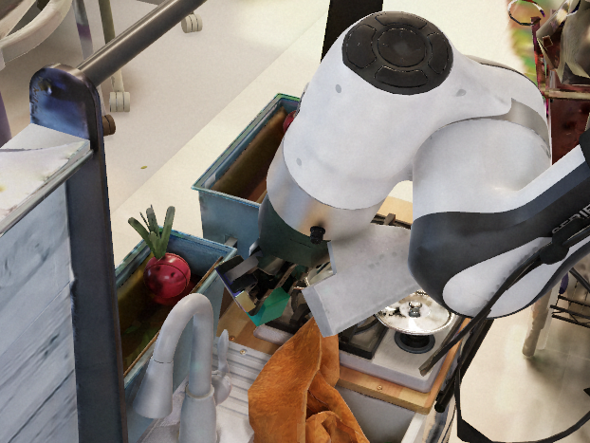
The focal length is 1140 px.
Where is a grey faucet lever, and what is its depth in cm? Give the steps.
Location: (220, 396)
Opposite edges: (218, 339), (223, 402)
Span in pixels = sqrt((223 - 218)**2 + (402 - 339)**2) = 63 px
True span ~ 6.8 cm
Depth = focal length * true span / span in pixels = 1140 * 6.8 / 63 = 123.0 cm
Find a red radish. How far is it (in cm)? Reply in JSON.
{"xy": [161, 267], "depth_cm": 120.3}
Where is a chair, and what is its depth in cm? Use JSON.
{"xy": [118, 93], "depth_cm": 289.3}
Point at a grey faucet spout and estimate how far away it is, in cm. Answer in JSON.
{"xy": [158, 375], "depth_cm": 106.4}
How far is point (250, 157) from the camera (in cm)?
144.9
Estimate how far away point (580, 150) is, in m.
0.677
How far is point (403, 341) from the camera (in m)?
1.370
